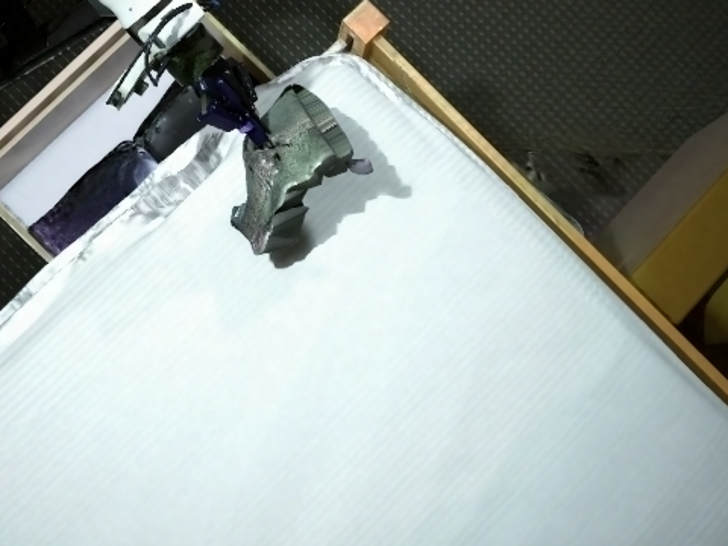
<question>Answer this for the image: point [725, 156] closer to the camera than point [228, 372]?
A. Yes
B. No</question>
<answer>B</answer>
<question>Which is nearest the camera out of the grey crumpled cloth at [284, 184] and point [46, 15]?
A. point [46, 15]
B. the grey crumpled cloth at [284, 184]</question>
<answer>B</answer>
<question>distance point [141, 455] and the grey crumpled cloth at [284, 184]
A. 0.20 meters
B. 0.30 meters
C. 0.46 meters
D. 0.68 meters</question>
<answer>C</answer>
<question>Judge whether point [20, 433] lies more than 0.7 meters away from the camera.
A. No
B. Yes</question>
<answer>B</answer>
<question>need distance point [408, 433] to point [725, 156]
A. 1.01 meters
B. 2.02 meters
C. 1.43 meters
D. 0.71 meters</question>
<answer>A</answer>
